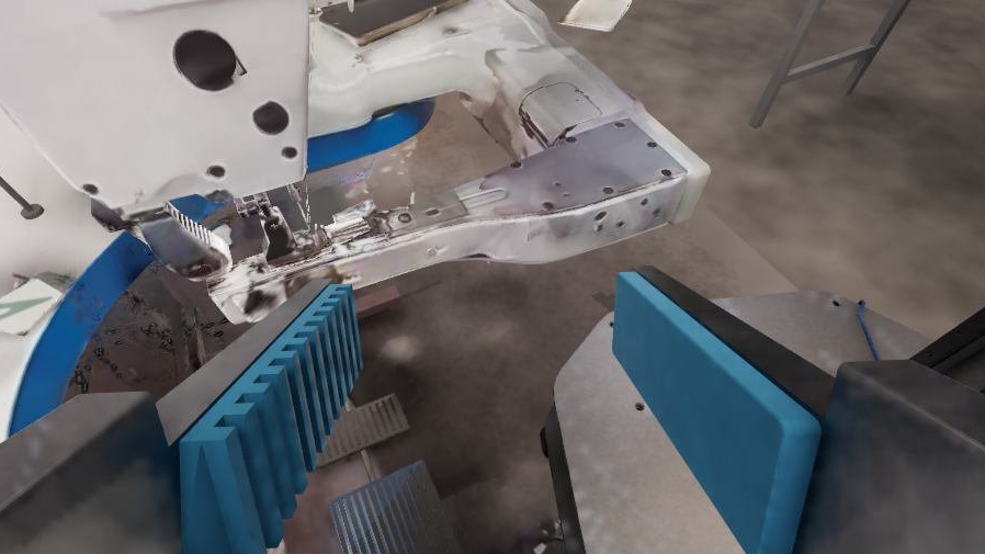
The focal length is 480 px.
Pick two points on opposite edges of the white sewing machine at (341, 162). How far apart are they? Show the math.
Real span ≈ 41.3 cm
Edges: (49, 162), (706, 162)
Apparent span = 706 - 49 = 657 px
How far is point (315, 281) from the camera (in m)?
0.084
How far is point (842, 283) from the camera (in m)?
1.292
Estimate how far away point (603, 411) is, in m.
0.670
